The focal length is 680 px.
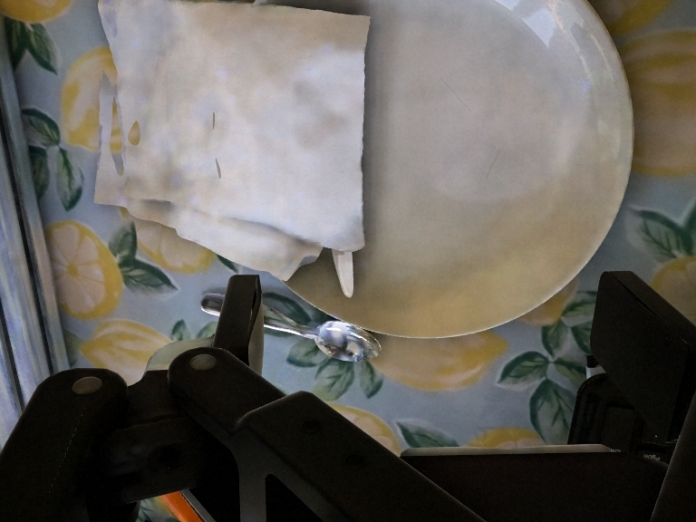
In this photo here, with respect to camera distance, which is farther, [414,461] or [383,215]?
[383,215]

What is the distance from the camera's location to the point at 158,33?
0.397m

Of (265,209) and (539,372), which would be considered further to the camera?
(539,372)

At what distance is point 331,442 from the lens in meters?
0.088

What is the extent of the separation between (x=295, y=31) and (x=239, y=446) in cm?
28.6

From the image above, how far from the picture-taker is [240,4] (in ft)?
1.157

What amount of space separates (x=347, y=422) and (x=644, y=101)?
12.16 inches

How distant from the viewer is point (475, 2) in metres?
0.335

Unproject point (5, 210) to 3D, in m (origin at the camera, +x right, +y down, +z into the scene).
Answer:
(-0.228, -0.034, 0.441)

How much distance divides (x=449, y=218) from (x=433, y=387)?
0.118 meters

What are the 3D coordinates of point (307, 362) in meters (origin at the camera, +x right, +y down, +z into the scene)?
(-0.027, 0.069, 0.461)

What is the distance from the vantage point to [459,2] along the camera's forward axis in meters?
0.338

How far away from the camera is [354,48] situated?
0.340m

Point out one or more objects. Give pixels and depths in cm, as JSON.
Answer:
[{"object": "white napkin", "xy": [277, 136], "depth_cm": 36.5}, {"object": "metal utensil", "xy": [329, 338], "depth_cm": 44.4}, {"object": "knife", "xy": [344, 265], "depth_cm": 39.7}]

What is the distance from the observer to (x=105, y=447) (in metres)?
0.105

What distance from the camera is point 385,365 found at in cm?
44.4

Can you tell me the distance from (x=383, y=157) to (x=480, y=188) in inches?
2.20

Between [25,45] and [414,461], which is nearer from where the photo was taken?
[414,461]
